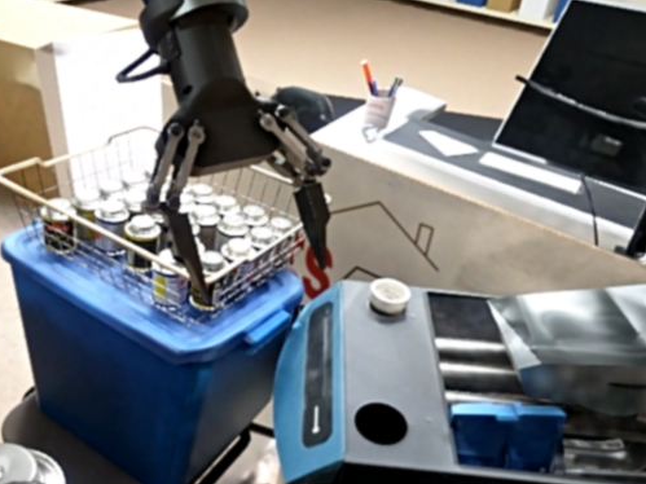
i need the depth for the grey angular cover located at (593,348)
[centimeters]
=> 104.3
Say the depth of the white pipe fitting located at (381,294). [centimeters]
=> 125.6
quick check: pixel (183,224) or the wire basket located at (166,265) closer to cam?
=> pixel (183,224)
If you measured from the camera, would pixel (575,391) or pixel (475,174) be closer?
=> pixel (575,391)
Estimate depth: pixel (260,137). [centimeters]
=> 41.4
